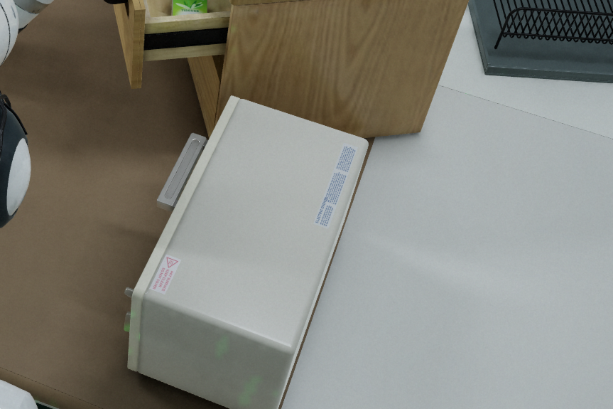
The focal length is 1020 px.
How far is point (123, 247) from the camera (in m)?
1.495
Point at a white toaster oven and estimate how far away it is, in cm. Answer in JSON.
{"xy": [189, 323], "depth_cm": 120.8}
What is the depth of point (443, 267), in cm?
150.4
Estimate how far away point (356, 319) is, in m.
1.438
